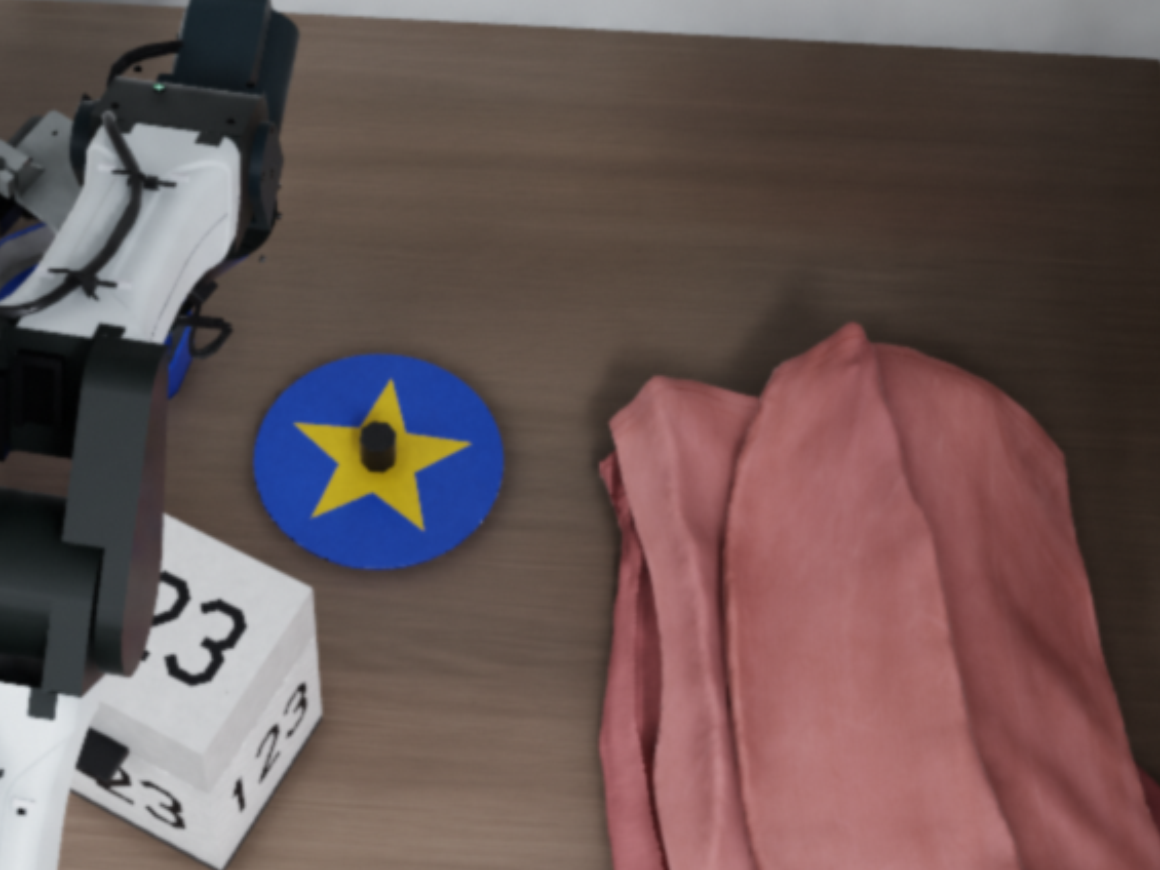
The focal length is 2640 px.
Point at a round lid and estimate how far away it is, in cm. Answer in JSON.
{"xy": [428, 477], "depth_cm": 136.6}
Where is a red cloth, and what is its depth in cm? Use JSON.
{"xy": [941, 756], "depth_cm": 121.6}
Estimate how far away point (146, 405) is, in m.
0.945
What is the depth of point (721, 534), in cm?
130.8
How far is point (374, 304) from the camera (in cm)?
143.6
